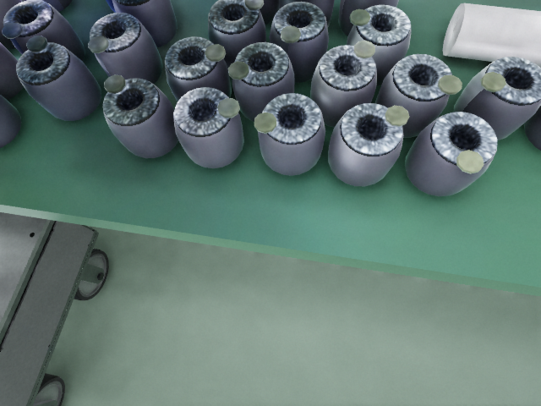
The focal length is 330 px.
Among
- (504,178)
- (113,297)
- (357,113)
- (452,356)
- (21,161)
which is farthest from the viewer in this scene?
(113,297)

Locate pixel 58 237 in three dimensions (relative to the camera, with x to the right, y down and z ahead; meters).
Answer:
(-0.435, 0.070, 0.668)

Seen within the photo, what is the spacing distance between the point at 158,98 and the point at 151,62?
6.9 centimetres

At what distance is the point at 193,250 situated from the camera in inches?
40.14

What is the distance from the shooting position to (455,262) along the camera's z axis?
0.774 feet

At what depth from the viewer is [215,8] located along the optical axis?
0.904 feet

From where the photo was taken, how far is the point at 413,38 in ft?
1.034

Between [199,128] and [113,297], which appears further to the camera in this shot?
[113,297]

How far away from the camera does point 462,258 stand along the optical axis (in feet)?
0.777

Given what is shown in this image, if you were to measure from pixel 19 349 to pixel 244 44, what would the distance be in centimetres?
69.7

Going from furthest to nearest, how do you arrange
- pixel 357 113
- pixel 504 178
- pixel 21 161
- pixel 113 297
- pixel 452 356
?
pixel 113 297 → pixel 452 356 → pixel 21 161 → pixel 504 178 → pixel 357 113

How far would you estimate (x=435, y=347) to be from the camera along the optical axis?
889mm

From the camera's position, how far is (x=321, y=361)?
0.889 meters

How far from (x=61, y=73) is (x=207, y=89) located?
122 millimetres

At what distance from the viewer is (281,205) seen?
258mm

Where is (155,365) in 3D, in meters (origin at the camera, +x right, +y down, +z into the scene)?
(-0.319, 0.453, 0.905)

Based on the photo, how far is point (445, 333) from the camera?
0.900 metres

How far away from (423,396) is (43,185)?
38.34 inches

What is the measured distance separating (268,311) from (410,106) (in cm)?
81.0

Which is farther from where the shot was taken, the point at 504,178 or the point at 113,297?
the point at 113,297

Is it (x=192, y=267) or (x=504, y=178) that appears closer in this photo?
(x=504, y=178)

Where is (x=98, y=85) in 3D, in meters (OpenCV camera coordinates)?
(-0.159, -0.109, 0.301)

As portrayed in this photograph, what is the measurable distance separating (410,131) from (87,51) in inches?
12.61
